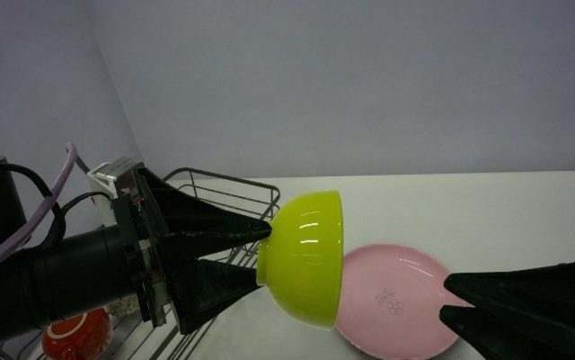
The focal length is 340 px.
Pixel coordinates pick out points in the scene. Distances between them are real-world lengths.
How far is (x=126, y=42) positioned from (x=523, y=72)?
78.2cm

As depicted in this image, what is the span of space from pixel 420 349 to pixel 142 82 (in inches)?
28.81

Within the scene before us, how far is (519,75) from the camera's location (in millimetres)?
638

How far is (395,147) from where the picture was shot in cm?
76.1

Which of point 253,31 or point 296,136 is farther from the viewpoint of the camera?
point 296,136

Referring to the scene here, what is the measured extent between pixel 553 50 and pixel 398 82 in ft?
0.869

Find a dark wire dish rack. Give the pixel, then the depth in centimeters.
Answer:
(267,186), 61.8 centimeters

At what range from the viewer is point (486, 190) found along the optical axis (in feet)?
2.315

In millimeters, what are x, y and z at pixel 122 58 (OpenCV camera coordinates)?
(-353, -261, 732)

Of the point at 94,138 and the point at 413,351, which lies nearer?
the point at 413,351

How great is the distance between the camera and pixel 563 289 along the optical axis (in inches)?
9.04

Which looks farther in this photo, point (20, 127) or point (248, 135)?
point (248, 135)

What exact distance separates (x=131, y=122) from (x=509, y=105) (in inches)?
32.58

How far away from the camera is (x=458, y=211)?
0.667m

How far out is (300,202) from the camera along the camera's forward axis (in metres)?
0.264

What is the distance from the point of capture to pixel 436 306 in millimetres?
505

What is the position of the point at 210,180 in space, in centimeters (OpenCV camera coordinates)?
(-19.6, 0.1, 87.1)

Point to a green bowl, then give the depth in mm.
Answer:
[312, 259], 232 mm

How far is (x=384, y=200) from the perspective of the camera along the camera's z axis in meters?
0.722
